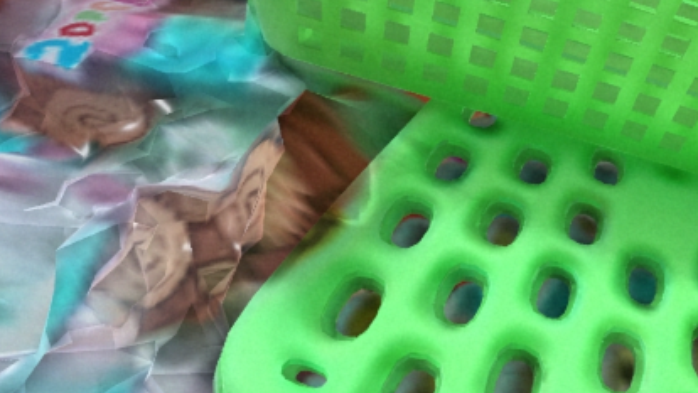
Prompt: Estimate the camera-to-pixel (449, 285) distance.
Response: 16.7 cm

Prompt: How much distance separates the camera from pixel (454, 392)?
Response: 14.2 cm

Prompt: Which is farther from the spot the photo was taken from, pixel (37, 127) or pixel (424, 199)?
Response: Pixel (37, 127)

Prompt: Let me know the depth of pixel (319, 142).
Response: 17.7 cm

